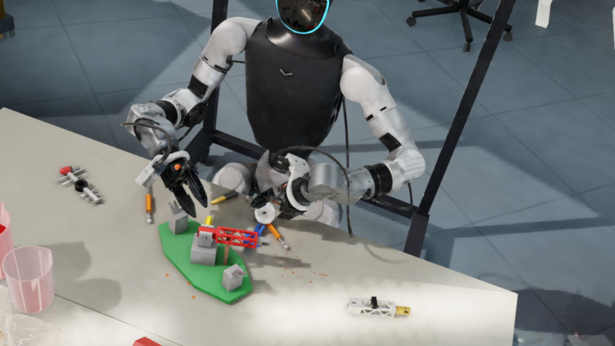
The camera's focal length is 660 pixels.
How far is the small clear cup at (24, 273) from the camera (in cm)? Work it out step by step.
Real span ≈ 11.5 cm
Opposite edges: (24, 245), (26, 313)
Span in pixels = √((26 − 24)² + (313 − 245)²) = 68 px
Depth = focal length × real span ÷ span in pixels = 660 × 11.5 ÷ 68 = 111.6 cm
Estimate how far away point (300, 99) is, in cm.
133.9
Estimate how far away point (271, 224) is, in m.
1.374
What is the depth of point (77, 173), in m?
1.389
